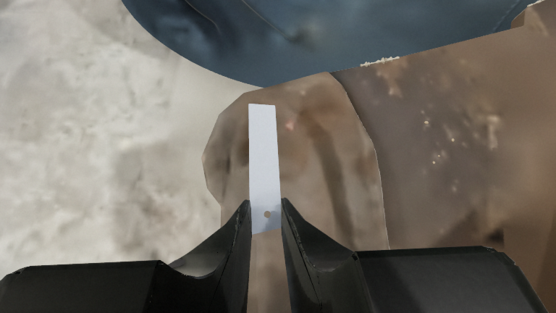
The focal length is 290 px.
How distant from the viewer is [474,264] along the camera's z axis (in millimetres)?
34

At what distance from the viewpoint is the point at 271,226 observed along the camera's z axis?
0.149 m

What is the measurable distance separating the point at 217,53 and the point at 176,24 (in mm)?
108

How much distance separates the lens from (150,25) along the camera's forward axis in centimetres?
65.2

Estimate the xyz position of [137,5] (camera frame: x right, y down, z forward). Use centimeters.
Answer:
(-31.1, -33.3, 63.7)

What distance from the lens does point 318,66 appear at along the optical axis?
0.596 metres

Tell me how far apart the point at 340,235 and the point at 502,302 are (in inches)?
6.62

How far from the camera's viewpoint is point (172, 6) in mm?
618

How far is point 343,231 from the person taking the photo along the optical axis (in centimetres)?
19.9

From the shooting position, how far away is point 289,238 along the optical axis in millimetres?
106

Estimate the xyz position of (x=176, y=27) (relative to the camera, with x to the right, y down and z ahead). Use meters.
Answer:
(-0.223, -0.284, 0.633)

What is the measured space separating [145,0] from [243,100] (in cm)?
56.4

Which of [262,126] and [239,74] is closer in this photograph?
[262,126]

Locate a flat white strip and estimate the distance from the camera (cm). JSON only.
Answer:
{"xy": [268, 150], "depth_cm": 15.8}

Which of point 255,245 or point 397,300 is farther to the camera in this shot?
point 255,245

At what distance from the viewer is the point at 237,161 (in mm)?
201

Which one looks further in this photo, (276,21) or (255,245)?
(276,21)

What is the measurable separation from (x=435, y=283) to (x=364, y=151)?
0.582ft
